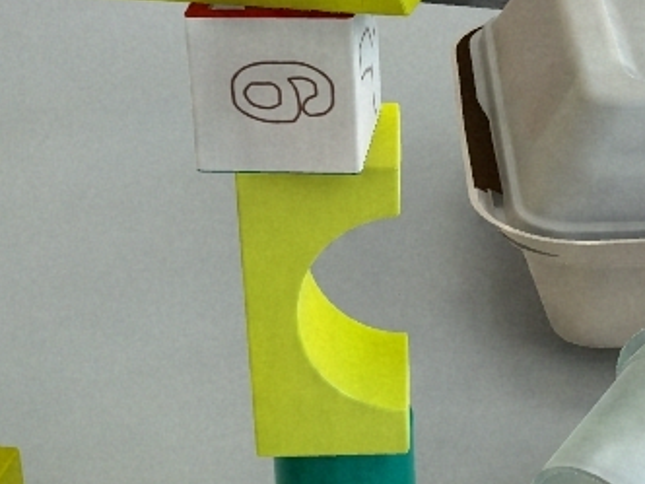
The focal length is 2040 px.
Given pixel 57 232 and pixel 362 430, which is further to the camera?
pixel 57 232

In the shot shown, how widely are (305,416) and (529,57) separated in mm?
199

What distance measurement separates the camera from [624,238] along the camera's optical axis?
0.50 meters

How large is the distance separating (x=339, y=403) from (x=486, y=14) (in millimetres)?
399

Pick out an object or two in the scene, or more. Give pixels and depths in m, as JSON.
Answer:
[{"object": "white block", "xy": [298, 119], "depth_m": 0.357}]

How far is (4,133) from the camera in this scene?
686 millimetres

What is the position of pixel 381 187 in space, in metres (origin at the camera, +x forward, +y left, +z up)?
(0.365, -0.011, 0.010)

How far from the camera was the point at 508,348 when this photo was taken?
543mm

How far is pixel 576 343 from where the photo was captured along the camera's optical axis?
0.53m

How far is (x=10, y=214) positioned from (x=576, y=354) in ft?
0.63

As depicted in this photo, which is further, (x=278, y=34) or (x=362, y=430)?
(x=362, y=430)

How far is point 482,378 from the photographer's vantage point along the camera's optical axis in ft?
1.74

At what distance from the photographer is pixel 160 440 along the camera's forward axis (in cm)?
51.2

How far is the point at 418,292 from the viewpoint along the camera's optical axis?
1.880 ft

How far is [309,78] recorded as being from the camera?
0.35m

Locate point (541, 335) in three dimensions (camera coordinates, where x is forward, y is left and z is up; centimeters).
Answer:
(54.8, -5.9, -2.5)

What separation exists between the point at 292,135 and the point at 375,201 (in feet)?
0.07
